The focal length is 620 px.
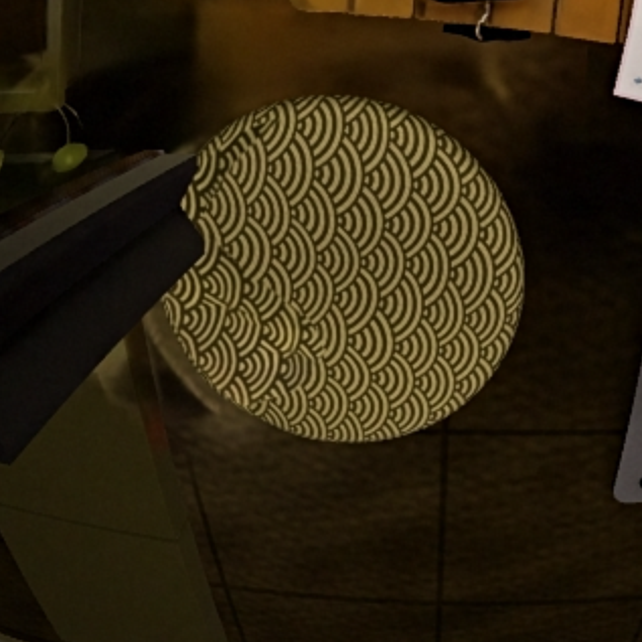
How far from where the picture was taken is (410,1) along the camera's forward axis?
1.186 feet

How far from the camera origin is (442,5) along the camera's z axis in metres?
0.36

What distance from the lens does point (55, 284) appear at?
7.7 centimetres

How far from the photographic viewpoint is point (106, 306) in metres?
0.09

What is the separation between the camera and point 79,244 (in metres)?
0.08

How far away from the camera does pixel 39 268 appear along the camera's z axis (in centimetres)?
6.9

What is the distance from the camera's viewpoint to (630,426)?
0.76 metres

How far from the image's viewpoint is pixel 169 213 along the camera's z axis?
0.11m

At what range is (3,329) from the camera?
2.64 inches
